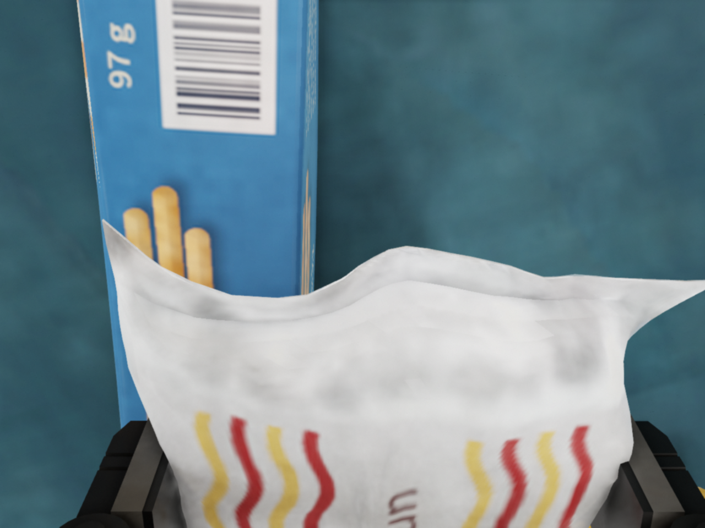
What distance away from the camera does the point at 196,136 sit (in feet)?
0.587

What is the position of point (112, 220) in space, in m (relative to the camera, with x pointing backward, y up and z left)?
(-0.190, 0.010, 0.055)

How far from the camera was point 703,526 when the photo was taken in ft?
0.406

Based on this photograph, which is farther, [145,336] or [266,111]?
[266,111]

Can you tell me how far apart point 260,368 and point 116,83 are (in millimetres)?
78

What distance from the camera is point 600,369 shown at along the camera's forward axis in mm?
131

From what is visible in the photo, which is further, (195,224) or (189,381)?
(195,224)

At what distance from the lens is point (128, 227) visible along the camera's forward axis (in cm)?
19.0

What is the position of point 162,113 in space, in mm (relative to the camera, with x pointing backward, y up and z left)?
(-177, 33, 41)

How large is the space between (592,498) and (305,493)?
0.050 metres

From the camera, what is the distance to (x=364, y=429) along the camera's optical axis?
12.9 centimetres

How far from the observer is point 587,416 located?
133mm

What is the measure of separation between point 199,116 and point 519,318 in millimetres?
85

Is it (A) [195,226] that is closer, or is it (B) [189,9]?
(B) [189,9]

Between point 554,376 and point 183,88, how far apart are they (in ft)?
0.321

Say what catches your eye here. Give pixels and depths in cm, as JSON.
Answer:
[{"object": "white snack bag", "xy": [484, 428], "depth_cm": 12.9}]

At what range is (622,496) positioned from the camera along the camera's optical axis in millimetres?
141

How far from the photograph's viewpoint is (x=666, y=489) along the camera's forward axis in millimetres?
135
